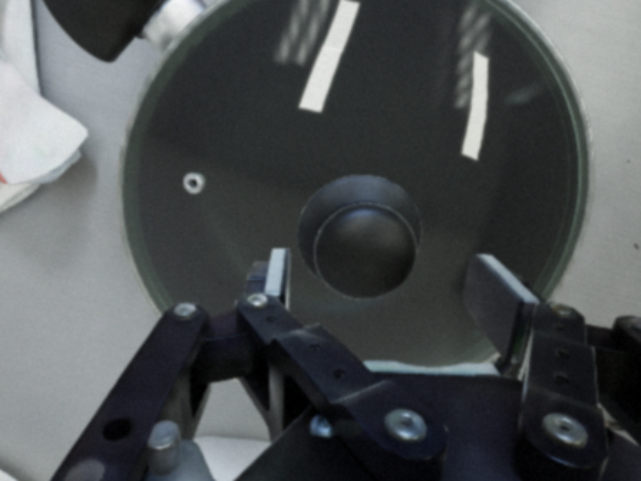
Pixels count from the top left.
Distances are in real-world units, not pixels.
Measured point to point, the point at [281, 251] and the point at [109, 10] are 5.4 in apart.
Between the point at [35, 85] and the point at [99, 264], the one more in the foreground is the point at [35, 85].
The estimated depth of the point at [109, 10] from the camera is 7.2 in.
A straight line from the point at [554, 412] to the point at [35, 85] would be 13.4 in long.
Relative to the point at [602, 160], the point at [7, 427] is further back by 3.0 in.
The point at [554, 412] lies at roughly 3.0 in from the camera.
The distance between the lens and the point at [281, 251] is 6.0 in.
